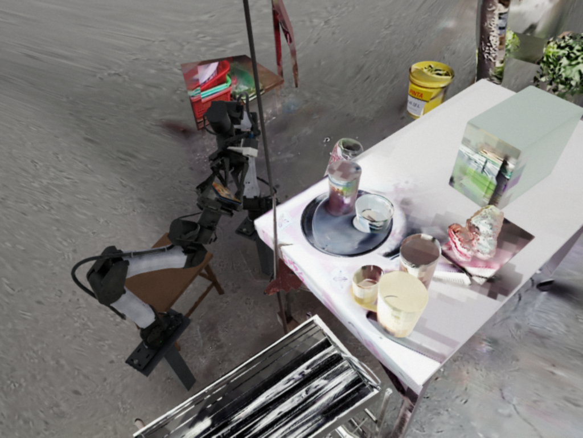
Report the depth difference of the red basket @ (216, 73) with respect to the point at (527, 147). No need to be exact. Don't use digits. -> sixty-two inches
Report the depth difference of the round tray @ (332, 226) with respect to the cream cylindrical container @ (398, 290). No need to be exact. Don't use digits. -> nine inches
Report the depth difference of the yellow bucket @ (423, 94) with respect to the smartphone @ (220, 191). No need to be exact. Don't use digits. -> fifty-five inches
Identify the one closer to the camera: the point at (142, 296) or the box @ (528, 152). -> the box @ (528, 152)
Find the distance between the point at (475, 236) and the camera. No need to be exact. Don't use digits. -> forty-three inches
Is the point at (222, 130) nearer to the camera than the point at (230, 396), or the other way round? -> the point at (230, 396)
I'd like to know which is nearer the camera: the point at (288, 380) or the point at (217, 193). -> the point at (288, 380)
How distant is the cream cylindrical container @ (398, 290) from the box @ (528, 152)? No need to be exact. Don't use digits. -> twenty inches
